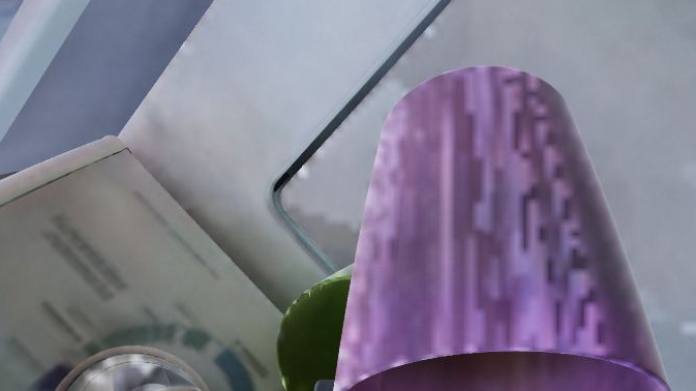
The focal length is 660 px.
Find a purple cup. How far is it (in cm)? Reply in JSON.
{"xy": [437, 320], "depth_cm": 12.6}
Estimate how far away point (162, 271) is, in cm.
31.5
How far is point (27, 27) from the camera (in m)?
0.359
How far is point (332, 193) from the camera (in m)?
0.334
